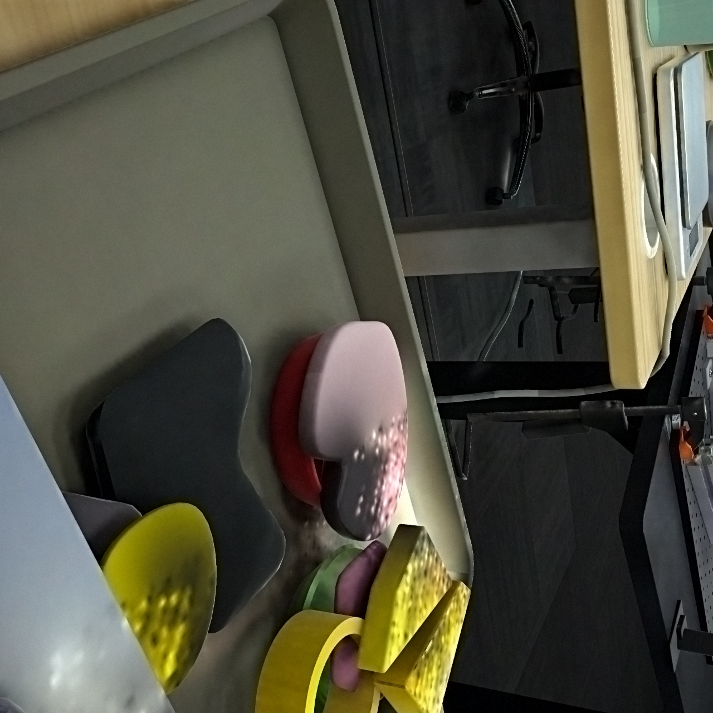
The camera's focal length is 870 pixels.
[request] From this vantage point, how far off is the office chair at x=460, y=99?
[reply] 238.9 centimetres.
[request] From where this photo was taken, how far away is the scale at x=673, y=141?
[reply] 78.0 centimetres.
[request] depth from camera for the yellow wedges at x=414, y=572
[reply] 40.1 centimetres.
[request] Is the camera closer to the spot at x=278, y=322 than to the spot at x=153, y=586?
[reply] No.
[request] Can you tell me which is farther away, the spot at x=76, y=617 or the spot at x=181, y=43?
[reply] The spot at x=181, y=43.
[request] What's the z-distance of the spot at x=54, y=566 from the camera?
[reply] 23.7 centimetres.
[request] How much larger is the depth of the spot at x=606, y=239 than that of the spot at x=30, y=699?
[reply] 46.1 centimetres.
